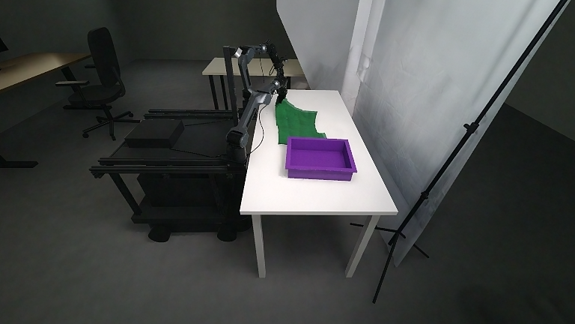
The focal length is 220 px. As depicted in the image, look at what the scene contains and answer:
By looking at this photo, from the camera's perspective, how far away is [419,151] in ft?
4.087

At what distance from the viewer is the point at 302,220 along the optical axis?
1.834 meters

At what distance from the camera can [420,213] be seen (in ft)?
4.176

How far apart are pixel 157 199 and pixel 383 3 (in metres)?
2.109

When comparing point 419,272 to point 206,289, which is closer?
point 206,289

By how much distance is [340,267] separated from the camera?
5.047ft

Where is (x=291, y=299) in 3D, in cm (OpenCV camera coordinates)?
(2.6, 85.3, 137.5)

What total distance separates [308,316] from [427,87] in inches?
57.01

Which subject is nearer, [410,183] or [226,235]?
[410,183]

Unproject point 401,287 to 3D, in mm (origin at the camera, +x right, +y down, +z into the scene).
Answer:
(746, 819, 1446)

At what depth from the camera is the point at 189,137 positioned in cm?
144.7

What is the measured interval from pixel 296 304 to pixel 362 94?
174.6 centimetres

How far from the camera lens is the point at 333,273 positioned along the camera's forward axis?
1.505 metres

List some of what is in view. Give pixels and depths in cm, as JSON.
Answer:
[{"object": "tub", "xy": [310, 151], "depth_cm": 130.3}]

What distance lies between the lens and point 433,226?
1816 millimetres

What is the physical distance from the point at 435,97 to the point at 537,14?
1.468 feet

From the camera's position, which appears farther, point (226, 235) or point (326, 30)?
point (326, 30)

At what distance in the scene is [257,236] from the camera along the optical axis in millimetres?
1161
